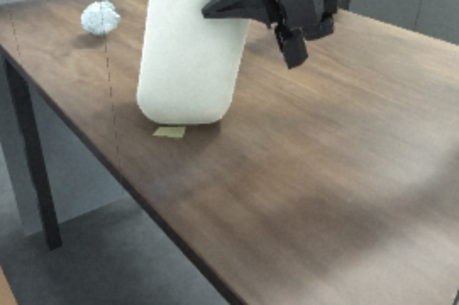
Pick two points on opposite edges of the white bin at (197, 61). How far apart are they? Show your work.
Physical size ~ 12.4 cm
Edges: (145, 35), (243, 47)
Apparent size = sqrt((243 - 145)**2 + (47 - 35)**2) = 99 px
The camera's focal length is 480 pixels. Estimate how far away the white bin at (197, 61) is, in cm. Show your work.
Distance = focal length * physical size / apparent size = 480 * 12.4 / 99 = 60.1 cm
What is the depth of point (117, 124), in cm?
66.8
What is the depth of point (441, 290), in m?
0.419
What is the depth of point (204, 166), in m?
0.580
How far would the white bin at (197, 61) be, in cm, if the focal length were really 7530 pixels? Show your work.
Distance = focal length * physical size / apparent size = 7530 * 12.4 / 99 = 943.2 cm
